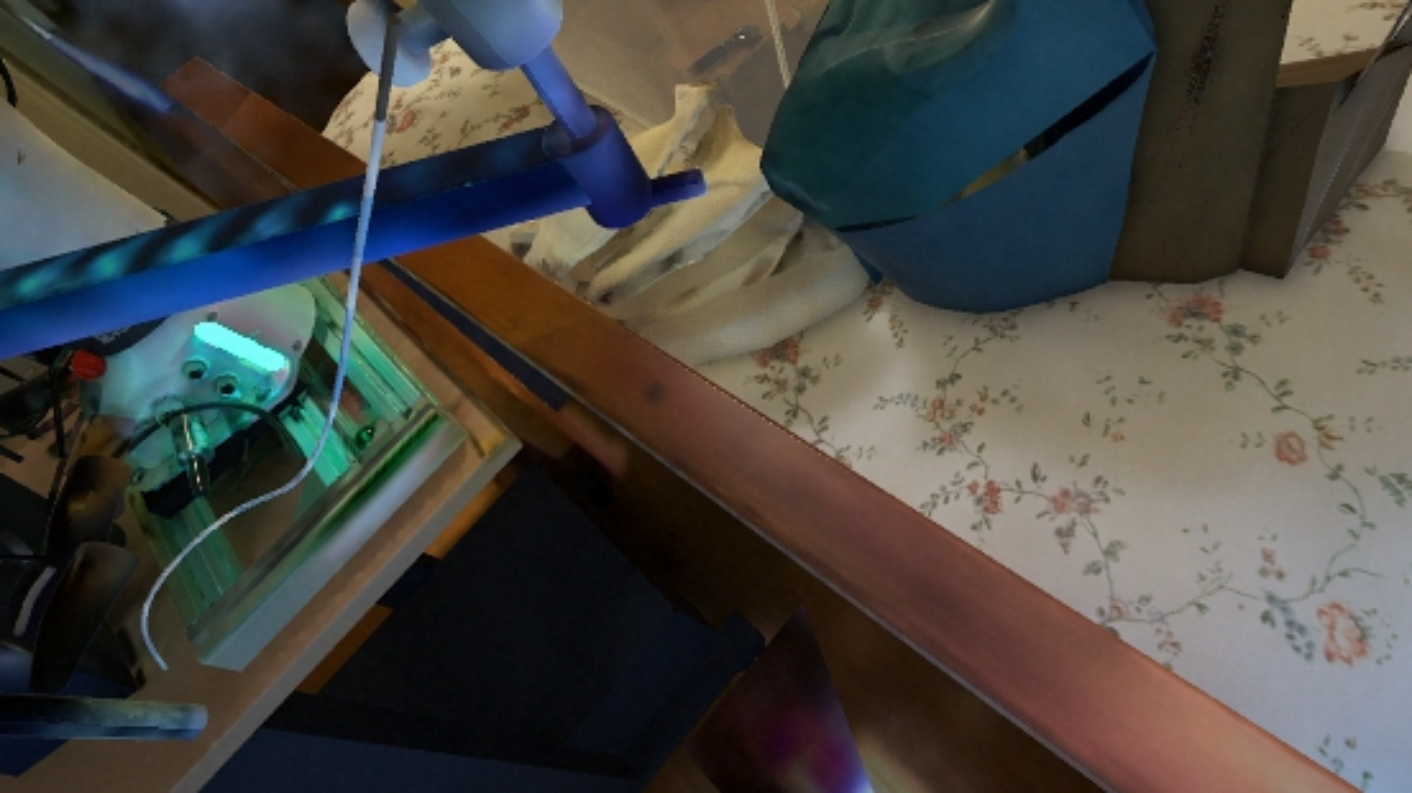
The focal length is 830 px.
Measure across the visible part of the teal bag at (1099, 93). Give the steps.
Physical span ≈ 40.9 cm
Edges: (783, 93), (1403, 93)
Span in the image = 1403 - 783 = 620 px
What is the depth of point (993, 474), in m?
0.605
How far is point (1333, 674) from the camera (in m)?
0.474
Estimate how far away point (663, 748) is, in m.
1.264
